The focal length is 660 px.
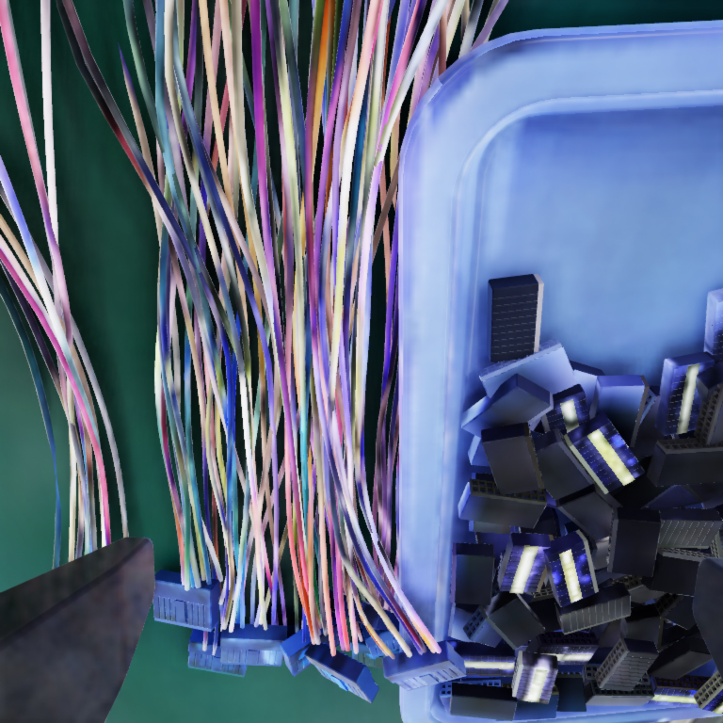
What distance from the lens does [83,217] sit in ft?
0.468

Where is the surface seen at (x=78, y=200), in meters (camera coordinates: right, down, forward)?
(-0.060, -0.034, 0.140)

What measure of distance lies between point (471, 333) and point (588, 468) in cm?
4.8

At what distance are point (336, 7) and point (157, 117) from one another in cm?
3.5

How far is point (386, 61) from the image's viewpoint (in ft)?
0.405

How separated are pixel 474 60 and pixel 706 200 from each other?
7.4 cm

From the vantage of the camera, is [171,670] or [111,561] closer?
[111,561]

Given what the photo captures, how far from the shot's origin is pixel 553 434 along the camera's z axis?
0.172 meters

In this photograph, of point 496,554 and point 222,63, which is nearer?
point 222,63

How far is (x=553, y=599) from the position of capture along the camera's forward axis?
0.211 m

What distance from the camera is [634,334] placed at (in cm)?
17.0

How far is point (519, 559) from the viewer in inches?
7.39

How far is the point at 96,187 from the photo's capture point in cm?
13.9

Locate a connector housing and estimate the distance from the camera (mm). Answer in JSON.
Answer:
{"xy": [630, 676], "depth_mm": 220}

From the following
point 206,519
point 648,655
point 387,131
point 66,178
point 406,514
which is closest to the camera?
point 387,131

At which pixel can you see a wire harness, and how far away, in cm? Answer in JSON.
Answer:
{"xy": [357, 675], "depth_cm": 20.2}

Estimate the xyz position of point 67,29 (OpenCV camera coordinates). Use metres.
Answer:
(-0.044, -0.050, 0.100)

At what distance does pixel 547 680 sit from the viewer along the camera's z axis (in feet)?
0.695

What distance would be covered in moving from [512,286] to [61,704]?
0.386 ft
